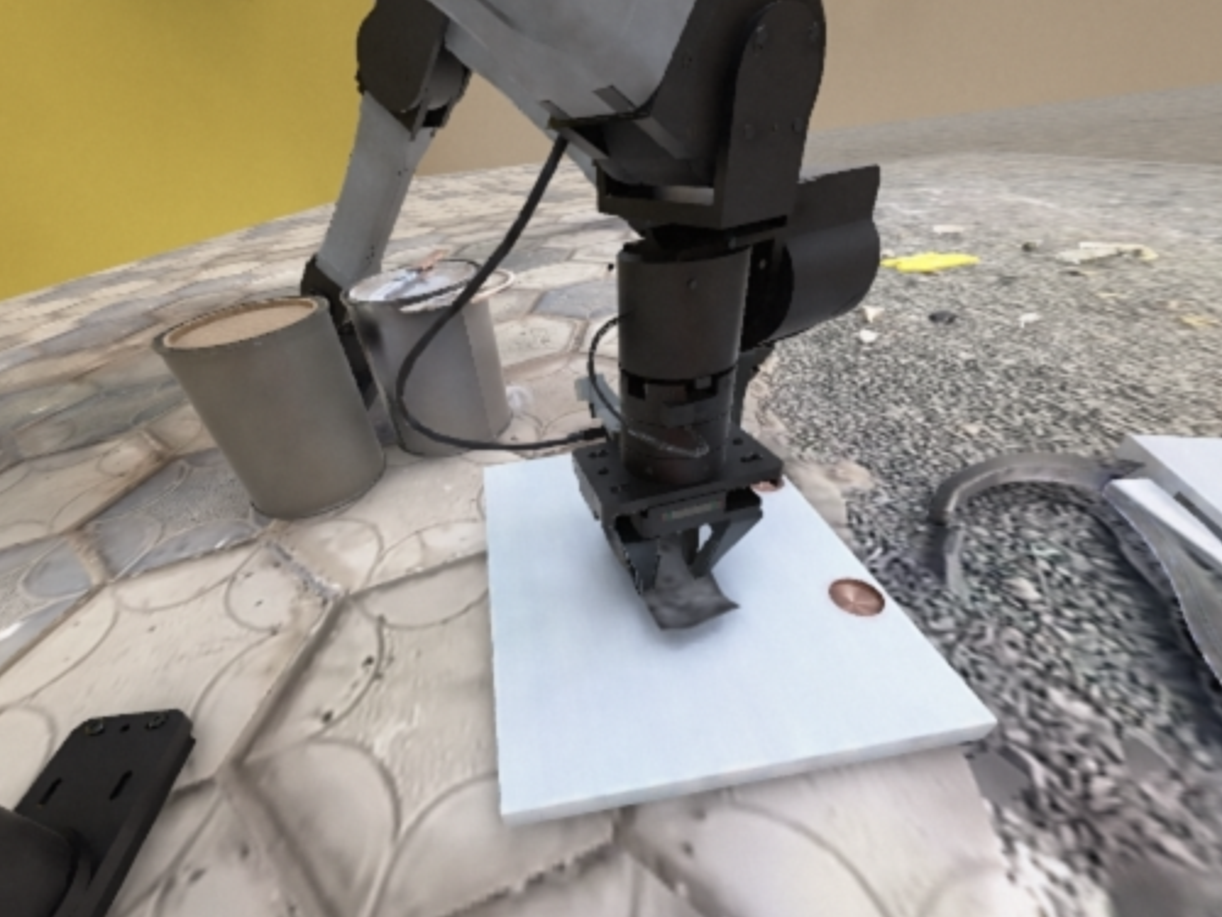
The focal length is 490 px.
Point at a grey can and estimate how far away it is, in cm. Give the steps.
Pixel: (292, 412)
Opposite edges: (245, 340), (311, 515)
Apparent span = sqrt((311 - 245)**2 + (515 - 340)**2) = 187 px
Actual span ~ 16.3 cm
Distance = focal length * actual span / apparent span = 490 * 16.3 / 187 = 42.7 cm
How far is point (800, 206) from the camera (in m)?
0.211
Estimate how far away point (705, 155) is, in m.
0.162
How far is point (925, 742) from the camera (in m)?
0.253
